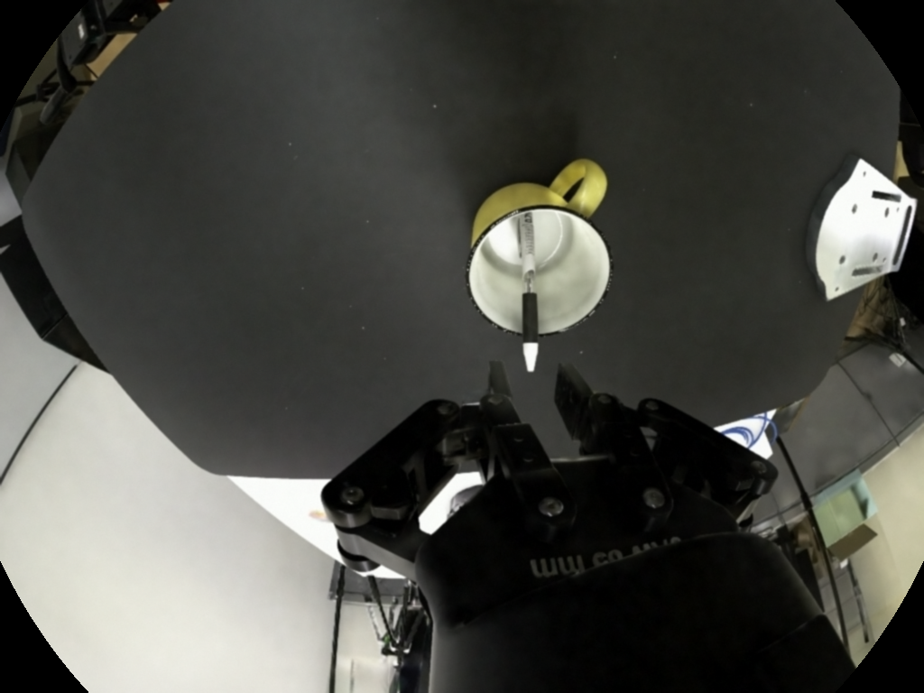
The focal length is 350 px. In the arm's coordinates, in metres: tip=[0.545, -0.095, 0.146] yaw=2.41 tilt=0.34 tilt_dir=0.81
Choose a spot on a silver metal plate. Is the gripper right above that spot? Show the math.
Silver metal plate: at (835, 244)
Going straight down, the gripper lands at: (504, 251)
Gap right in the picture ≈ 0.398 m
Gap up in the picture ≈ 0.068 m
Picture right, in the arm's axes = (cos(yaw), sin(yaw)) = (cos(2.41), sin(2.41)) = (-0.744, 0.668)
Picture up, in the arm's axes = (-sin(yaw), cos(yaw)) = (-0.668, -0.744)
Move = gap right × picture right + gap up × picture up = 0.398 × (-0.744, 0.668) + 0.068 × (-0.668, -0.744) = (-0.342, 0.215) m
Goal = tip + move = (0.545, -0.095) + (-0.342, 0.215) = (0.203, 0.120) m
Distance to move = √((-0.342)² + 0.215²) = 0.404 m
Lined up (within 0.02 m)? 0.404 ≥ 0.02, so no
